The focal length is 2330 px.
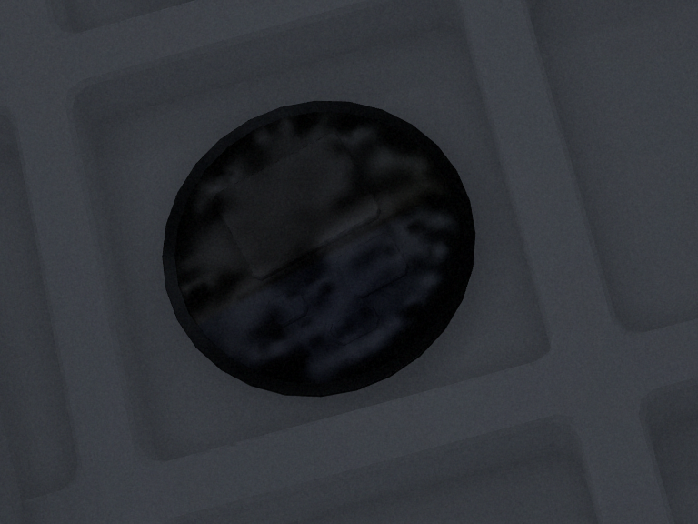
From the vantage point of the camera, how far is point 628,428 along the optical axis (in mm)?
348

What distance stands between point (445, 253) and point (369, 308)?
15 mm

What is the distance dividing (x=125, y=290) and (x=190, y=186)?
0.020 meters

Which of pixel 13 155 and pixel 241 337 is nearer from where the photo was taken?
pixel 241 337

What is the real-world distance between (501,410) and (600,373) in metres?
0.016

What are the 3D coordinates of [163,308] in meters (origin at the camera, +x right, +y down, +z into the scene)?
(-0.030, 0.008, 0.381)

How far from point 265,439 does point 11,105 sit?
73 millimetres

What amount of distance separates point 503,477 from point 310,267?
0.045 metres

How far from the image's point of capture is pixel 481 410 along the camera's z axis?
35.3cm

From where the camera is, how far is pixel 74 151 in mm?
379

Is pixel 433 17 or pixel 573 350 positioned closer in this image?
pixel 573 350

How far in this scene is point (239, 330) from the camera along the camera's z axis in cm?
36.9

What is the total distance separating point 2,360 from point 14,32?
55 mm

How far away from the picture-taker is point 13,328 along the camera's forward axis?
0.387 metres

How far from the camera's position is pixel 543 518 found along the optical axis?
1.188 ft

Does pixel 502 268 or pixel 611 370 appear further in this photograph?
pixel 502 268

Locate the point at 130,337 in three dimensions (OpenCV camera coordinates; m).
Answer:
(-0.035, 0.012, 0.378)

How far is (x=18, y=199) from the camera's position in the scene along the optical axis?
1.297ft

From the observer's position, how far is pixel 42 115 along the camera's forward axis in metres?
0.382

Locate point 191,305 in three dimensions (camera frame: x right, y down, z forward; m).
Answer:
(-0.025, 0.007, 0.372)

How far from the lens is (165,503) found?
14.02 inches
